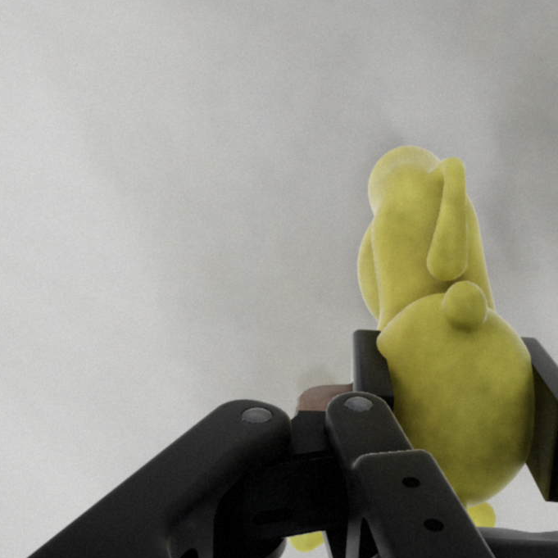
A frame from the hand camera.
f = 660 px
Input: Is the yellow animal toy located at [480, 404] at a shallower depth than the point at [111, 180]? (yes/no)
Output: Yes
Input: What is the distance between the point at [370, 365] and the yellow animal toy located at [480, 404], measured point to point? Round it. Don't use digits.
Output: One inch
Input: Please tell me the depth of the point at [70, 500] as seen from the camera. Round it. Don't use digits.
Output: Eleven inches
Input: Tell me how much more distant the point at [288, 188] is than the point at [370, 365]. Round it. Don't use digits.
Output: Four inches
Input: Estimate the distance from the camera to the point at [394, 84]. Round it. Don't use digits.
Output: Nine inches
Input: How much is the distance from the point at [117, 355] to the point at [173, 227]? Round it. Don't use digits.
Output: Two inches
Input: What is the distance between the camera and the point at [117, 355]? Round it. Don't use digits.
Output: Ten inches
